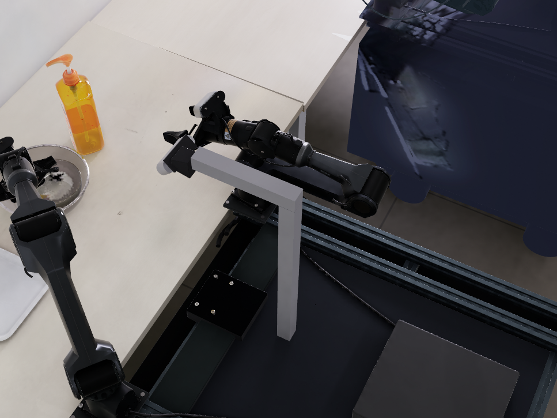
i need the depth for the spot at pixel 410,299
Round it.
about 1.8 m

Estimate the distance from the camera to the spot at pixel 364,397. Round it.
about 1.6 m

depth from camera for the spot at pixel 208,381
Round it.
about 1.7 m

